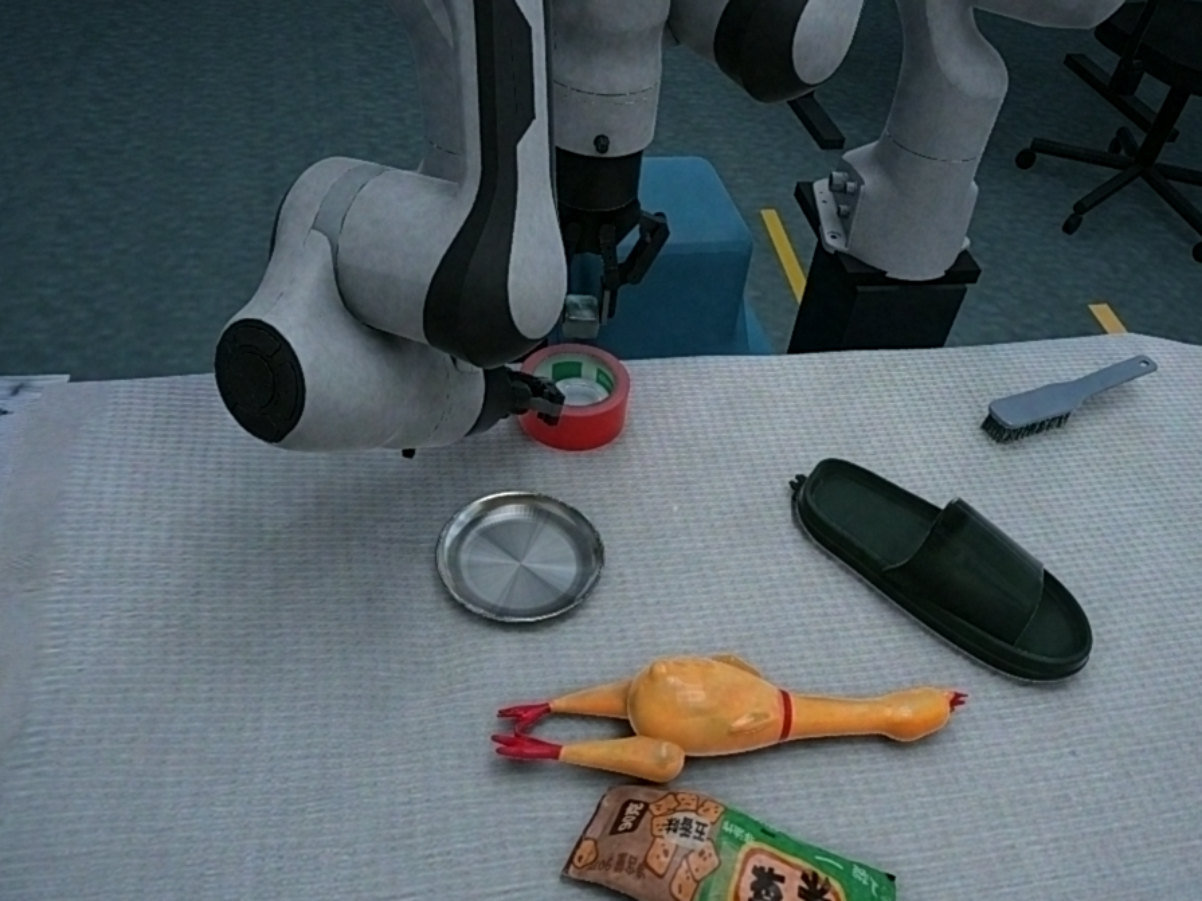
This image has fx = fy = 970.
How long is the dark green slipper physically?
0.278m
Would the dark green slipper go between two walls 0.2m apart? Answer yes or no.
Yes
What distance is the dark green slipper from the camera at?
0.776m
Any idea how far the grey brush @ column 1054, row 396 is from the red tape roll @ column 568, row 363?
0.490m
